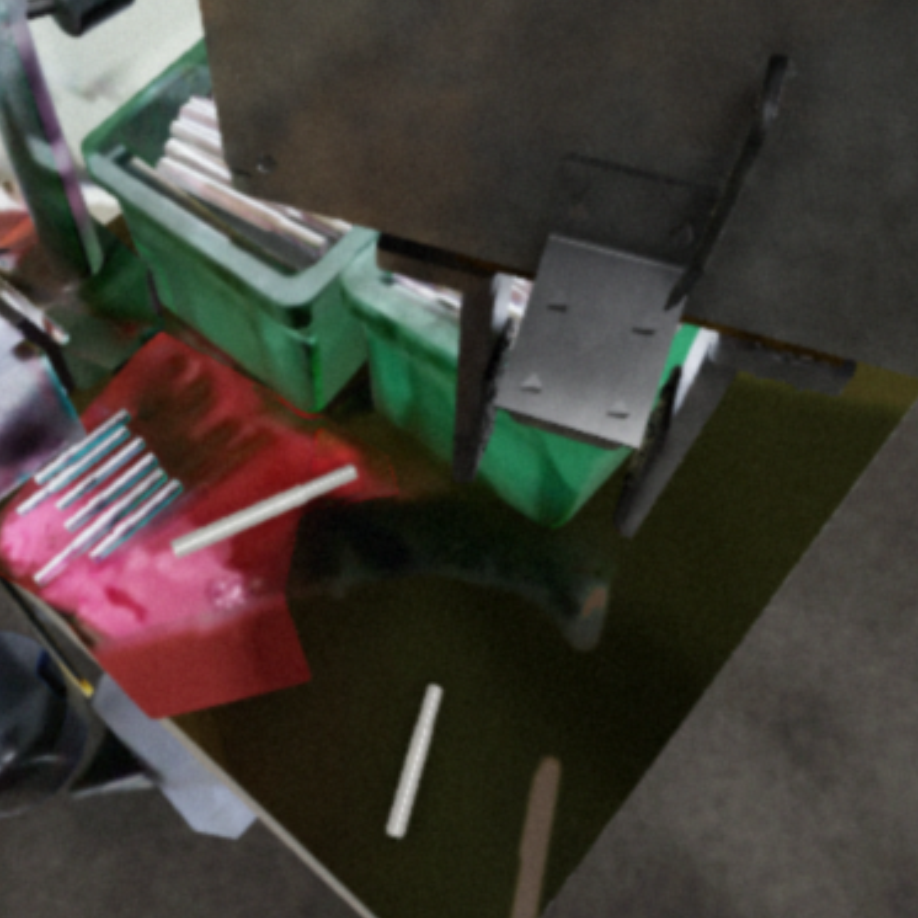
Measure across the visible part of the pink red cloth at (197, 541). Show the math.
True span ≈ 20.8 cm
Edges: (98, 661), (306, 413)
Apparent span = sqrt((306 - 98)^2 + (661 - 413)^2) = 324 px
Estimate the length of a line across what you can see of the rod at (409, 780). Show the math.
True span ≈ 8.4 cm
Edges: (393, 836), (436, 686)
Apparent span = sqrt((436 - 393)^2 + (836 - 686)^2) = 156 px
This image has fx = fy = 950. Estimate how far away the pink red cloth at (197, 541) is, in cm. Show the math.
Distance = focal length * true span / apparent span = 950 * 20.8 / 324 = 61.0 cm
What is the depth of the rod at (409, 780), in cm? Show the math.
Distance = focal length * true span / apparent span = 950 * 8.4 / 156 = 51.2 cm
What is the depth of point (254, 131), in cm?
18.5
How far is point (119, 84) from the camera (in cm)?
66.8
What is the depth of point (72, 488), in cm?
60.7
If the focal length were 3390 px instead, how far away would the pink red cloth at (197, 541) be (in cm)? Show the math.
Distance = focal length * true span / apparent span = 3390 * 20.8 / 324 = 217.6 cm
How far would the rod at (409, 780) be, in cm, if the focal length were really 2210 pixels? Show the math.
Distance = focal length * true span / apparent span = 2210 * 8.4 / 156 = 119.0 cm
